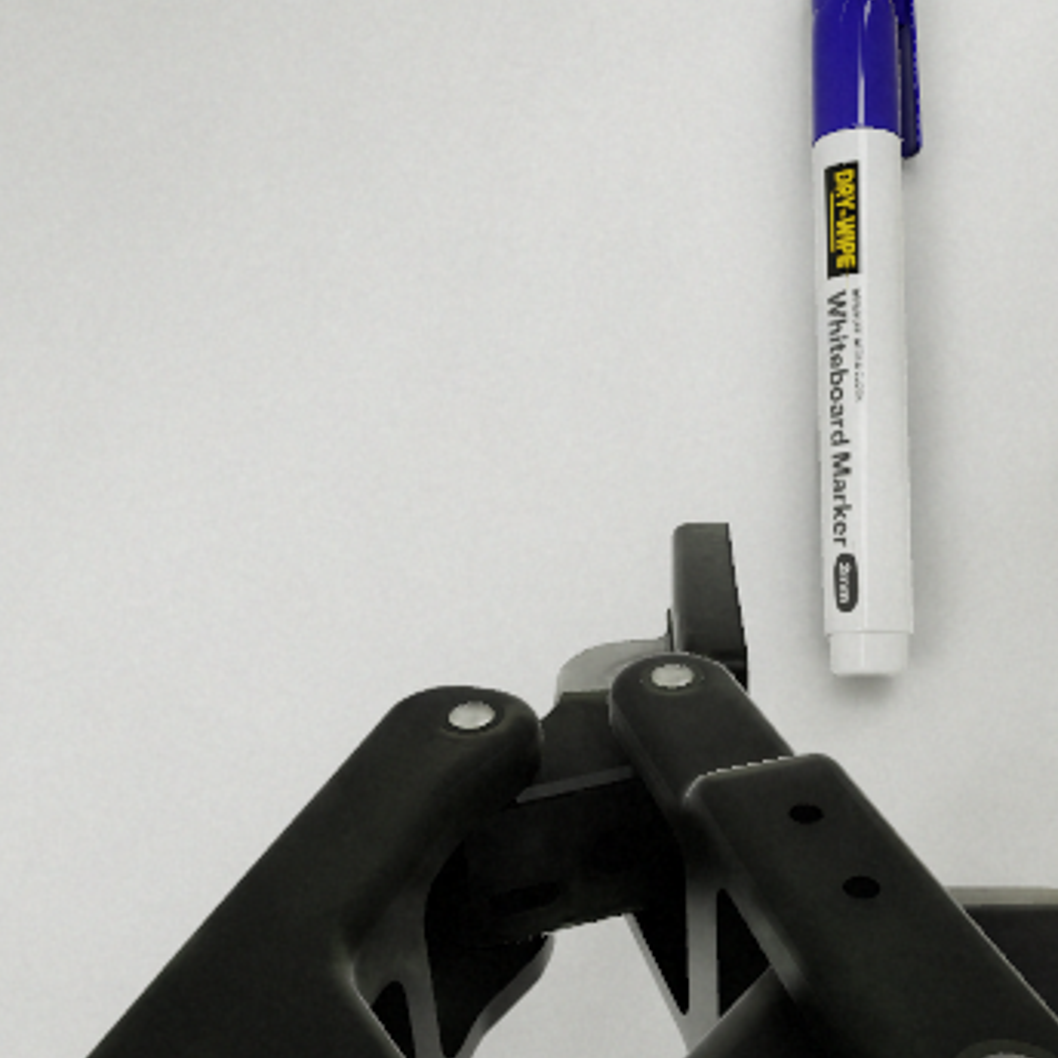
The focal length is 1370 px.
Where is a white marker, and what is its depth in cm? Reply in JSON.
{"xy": [847, 330], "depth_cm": 23.1}
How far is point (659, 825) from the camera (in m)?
0.12
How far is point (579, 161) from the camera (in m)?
0.25
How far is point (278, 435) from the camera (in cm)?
24.7
